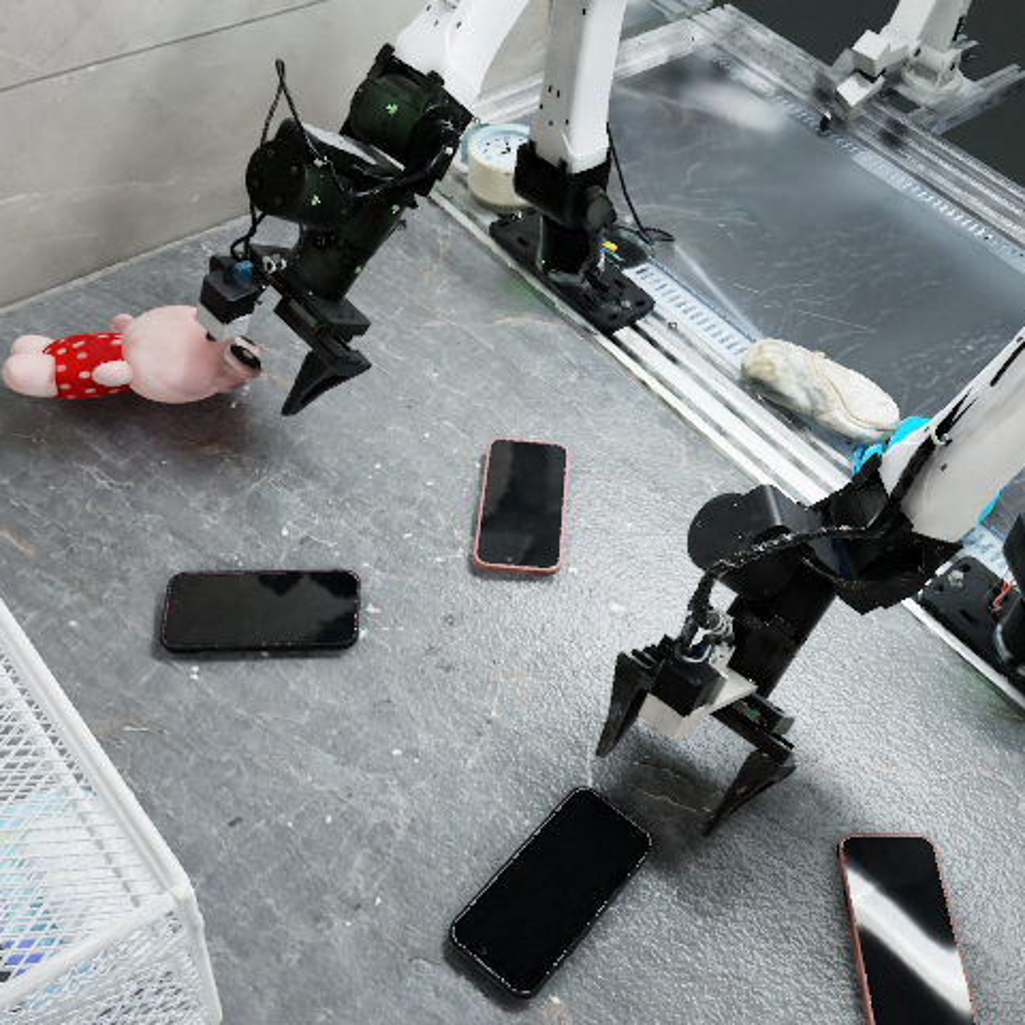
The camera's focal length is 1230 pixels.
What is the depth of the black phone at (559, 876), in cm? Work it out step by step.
Actual size ≈ 14.5 cm
Opposite edges: (485, 967), (616, 809)
Size in the image = sqrt((616 - 485)^2 + (967 - 809)^2) = 205 px
Distance = focal length * actual size / size in the image = 1230 * 14.5 / 205 = 87.0 cm
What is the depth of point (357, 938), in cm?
82.7
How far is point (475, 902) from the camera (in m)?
0.84
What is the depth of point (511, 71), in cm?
151.5
